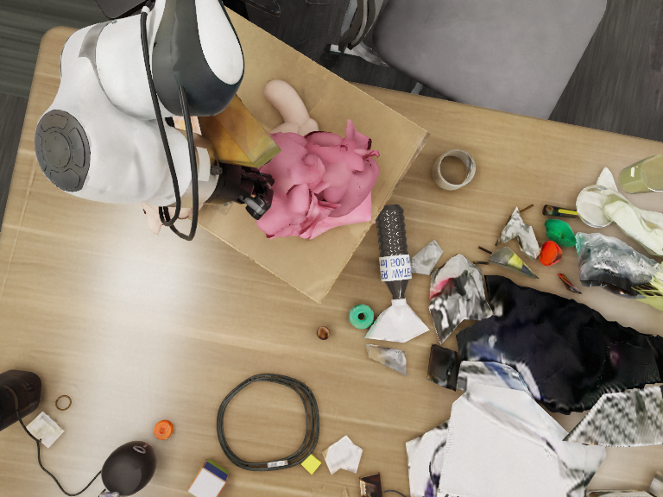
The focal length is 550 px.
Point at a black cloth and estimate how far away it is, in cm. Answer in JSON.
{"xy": [565, 372], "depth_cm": 111.2}
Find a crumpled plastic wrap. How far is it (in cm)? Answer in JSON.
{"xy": [598, 252], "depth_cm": 112.8}
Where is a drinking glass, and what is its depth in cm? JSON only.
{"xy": [634, 173], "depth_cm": 113.5}
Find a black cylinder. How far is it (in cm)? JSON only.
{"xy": [26, 385], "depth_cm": 107.2}
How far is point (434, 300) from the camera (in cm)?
116.0
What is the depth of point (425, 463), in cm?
115.0
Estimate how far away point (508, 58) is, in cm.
135.1
